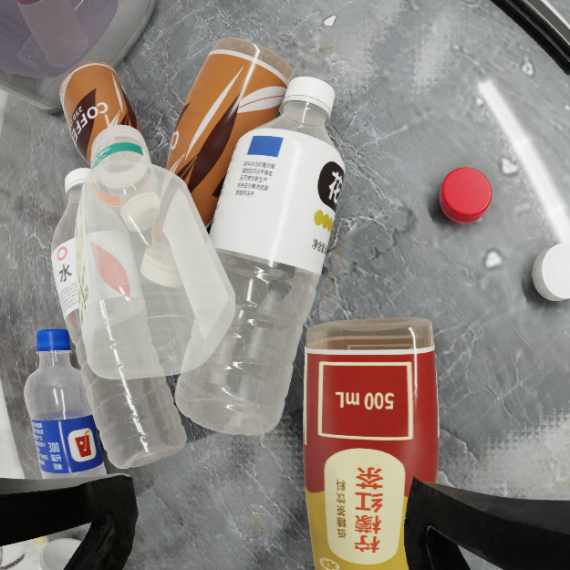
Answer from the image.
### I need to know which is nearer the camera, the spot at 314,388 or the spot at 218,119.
spot at 314,388

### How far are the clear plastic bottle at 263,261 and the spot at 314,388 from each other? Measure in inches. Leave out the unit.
2.4

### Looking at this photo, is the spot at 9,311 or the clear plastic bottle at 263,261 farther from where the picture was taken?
spot at 9,311

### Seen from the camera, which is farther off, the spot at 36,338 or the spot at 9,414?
spot at 9,414

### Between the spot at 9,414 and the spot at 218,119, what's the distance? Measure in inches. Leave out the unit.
16.0

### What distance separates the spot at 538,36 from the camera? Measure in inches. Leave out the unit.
7.0

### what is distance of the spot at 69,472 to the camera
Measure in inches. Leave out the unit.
8.6

